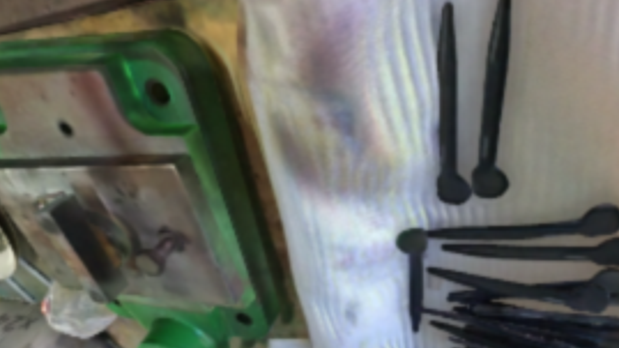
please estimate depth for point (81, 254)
27.0 centimetres or so.
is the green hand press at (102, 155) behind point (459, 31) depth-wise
yes
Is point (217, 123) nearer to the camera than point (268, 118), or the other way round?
Point (268, 118) sits closer.
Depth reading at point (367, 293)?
Around 26.7 centimetres.
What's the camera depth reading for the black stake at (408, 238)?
The camera is 24.7 centimetres from the black stake at (408, 238).
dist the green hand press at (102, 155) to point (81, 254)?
I get 5.8 centimetres.
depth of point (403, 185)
I'd estimate 23.5 centimetres.
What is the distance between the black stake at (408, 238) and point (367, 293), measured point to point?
I'd say 4.7 centimetres.
